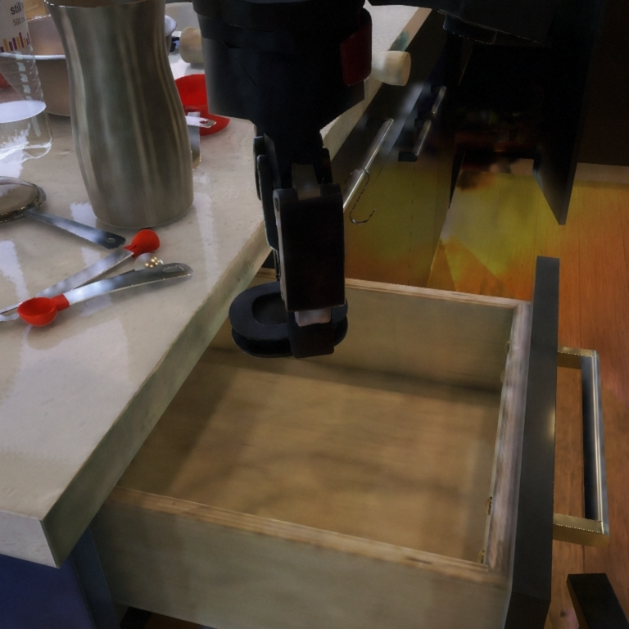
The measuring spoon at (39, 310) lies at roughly four hundred fifty-nine millimetres from the camera.
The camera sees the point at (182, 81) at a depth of seven hundred twenty-four millimetres.
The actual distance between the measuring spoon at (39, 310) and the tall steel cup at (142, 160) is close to one hundred thirty-three millimetres.
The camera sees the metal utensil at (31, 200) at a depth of five hundred eighty millimetres.
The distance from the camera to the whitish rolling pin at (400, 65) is eight hundred seven millimetres.
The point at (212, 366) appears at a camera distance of six hundred sixty-one millimetres.
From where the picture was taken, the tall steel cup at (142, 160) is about five hundred twenty-one millimetres away.
